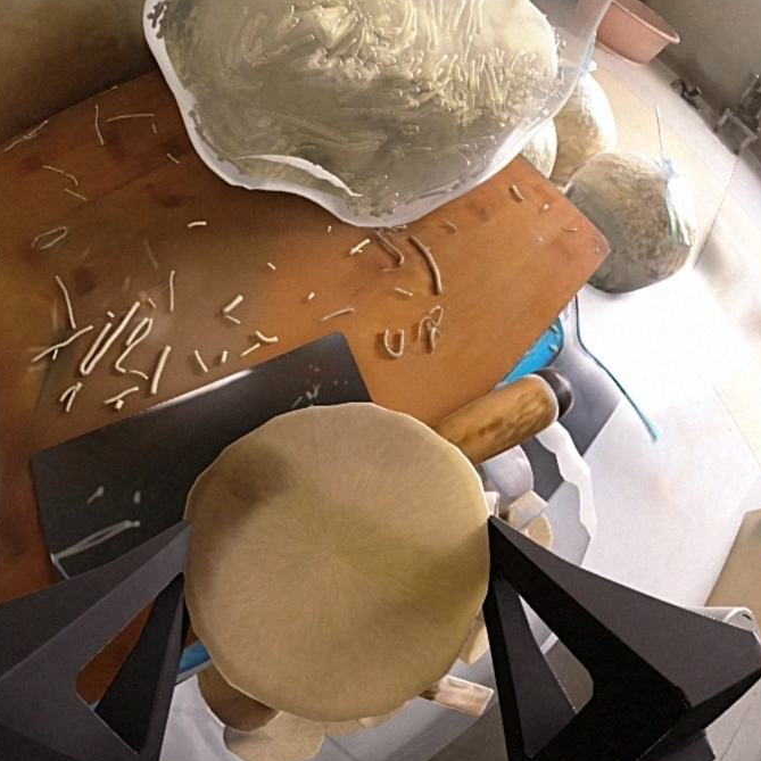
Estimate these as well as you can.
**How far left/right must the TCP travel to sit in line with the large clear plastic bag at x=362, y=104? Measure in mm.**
8 to the right

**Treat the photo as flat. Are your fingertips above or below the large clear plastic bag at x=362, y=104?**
below

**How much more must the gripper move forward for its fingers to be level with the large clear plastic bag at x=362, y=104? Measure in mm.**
107

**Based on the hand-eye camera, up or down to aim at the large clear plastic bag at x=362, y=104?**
up

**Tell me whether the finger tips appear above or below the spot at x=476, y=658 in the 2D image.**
above

